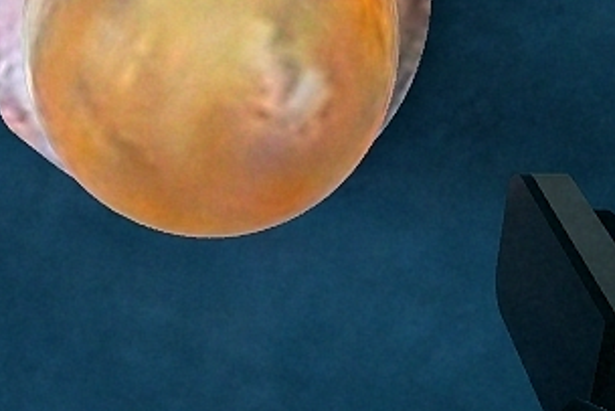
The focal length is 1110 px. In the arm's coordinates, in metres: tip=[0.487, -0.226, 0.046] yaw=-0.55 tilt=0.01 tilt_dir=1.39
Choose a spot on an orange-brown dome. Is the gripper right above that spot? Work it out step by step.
Orange-brown dome: at (223, 67)
Where the gripper would land: (196, 120)
Error right in the image ≈ 0.005 m
Error up in the image ≈ 0.010 m
Image right, in the arm's axes = (cos(yaw), sin(yaw)) = (cos(-0.55), sin(-0.55)) = (0.853, -0.523)
Image up, in the arm's axes = (-sin(yaw), cos(yaw)) = (0.523, 0.853)
Move = error right × image right + error up × image up = 0.005 × (0.853, -0.523) + 0.010 × (0.523, 0.853) = (0.009, 0.006) m
New position = tip + move = (0.487, -0.226) + (0.009, 0.006) = (0.496, -0.220) m
Length of the move = √(0.009² + 0.006²) = 0.011 m
Lined up (within 0.02 m)? 0.011 < 0.02, so yes
